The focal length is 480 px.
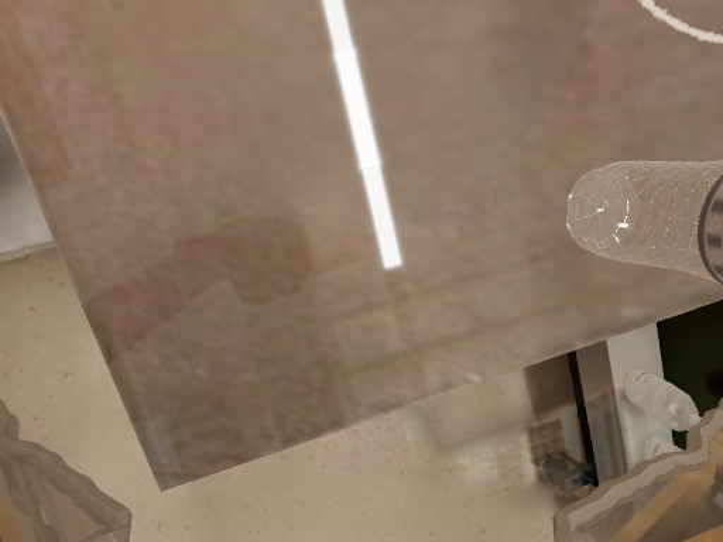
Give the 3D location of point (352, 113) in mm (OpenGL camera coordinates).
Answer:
(-5, 91, -276)

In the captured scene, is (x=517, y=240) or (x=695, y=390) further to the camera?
(x=695, y=390)

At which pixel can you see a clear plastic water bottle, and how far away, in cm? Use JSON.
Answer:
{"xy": [619, 195], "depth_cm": 26.3}

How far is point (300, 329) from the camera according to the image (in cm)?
29.3

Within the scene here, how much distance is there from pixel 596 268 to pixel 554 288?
0.033 meters

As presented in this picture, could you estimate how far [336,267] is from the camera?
0.291m

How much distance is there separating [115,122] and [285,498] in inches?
45.63

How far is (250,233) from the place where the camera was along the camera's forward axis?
277 mm

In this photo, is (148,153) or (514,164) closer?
(148,153)

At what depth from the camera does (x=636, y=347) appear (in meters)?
0.881

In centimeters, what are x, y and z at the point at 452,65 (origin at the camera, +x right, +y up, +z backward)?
(5.4, 12.1, -28.2)

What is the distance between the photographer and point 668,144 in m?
0.319

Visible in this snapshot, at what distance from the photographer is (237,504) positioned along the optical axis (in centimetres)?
118.5

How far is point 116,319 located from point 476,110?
0.798ft

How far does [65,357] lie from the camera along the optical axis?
3.420 feet

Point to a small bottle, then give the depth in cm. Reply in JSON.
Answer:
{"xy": [662, 393], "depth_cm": 80.7}

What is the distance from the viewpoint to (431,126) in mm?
286

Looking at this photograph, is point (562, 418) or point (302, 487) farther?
point (562, 418)

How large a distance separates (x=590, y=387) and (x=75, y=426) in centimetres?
111.8
